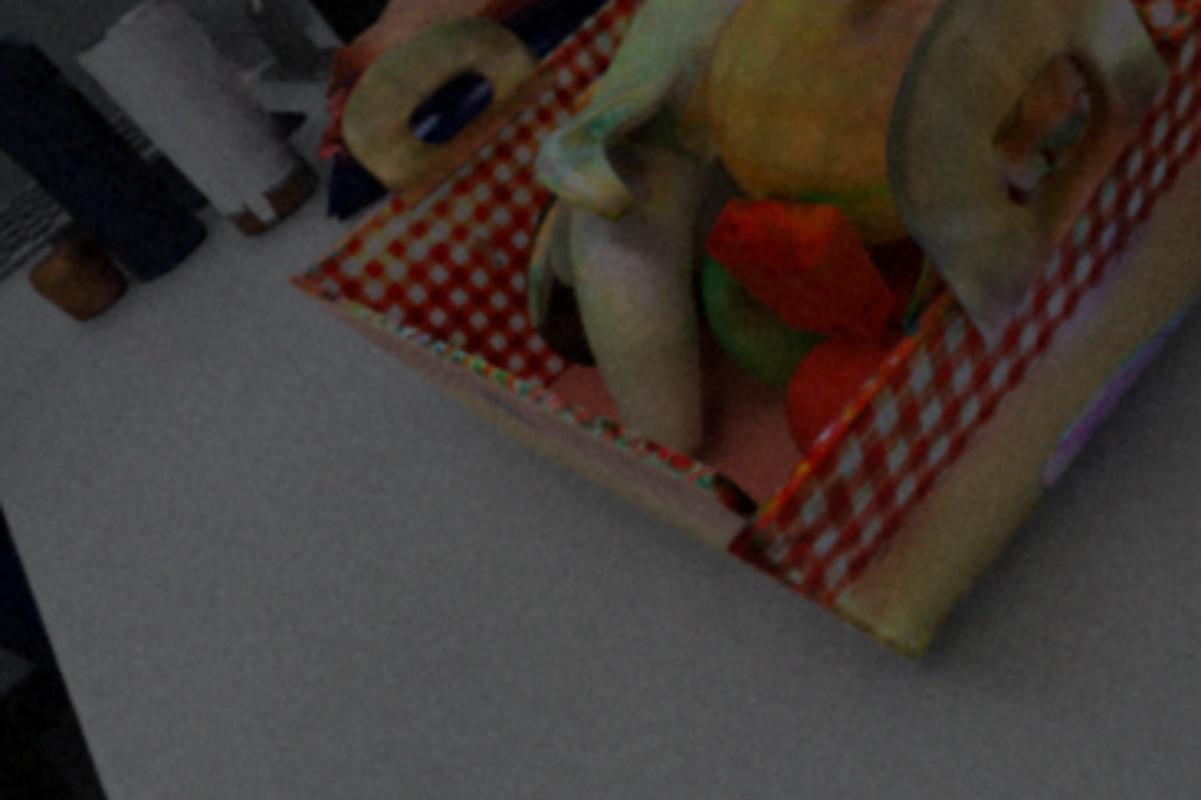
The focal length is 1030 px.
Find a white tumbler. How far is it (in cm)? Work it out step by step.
Location: (168, 100)
Opposite edges: (162, 150), (245, 84)
Span in the image = √((245 - 162)² + (150 - 84)²) = 106 px
True span ≈ 7.5 cm
Distance from the camera = focal length × true span / span in the image = 1030 × 7.5 / 106 = 72.9 cm
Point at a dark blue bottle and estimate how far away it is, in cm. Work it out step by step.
Location: (96, 195)
Opposite edges: (24, 173), (93, 105)
Span in the image = √((93 - 24)² + (173 - 105)²) = 97 px
True span ≈ 7.2 cm
Distance from the camera = focal length × true span / span in the image = 1030 × 7.2 / 97 = 76.5 cm
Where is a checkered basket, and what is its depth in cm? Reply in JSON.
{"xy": [1051, 359], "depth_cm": 23.7}
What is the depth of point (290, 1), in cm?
128.7
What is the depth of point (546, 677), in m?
0.32
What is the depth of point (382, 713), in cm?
34.6
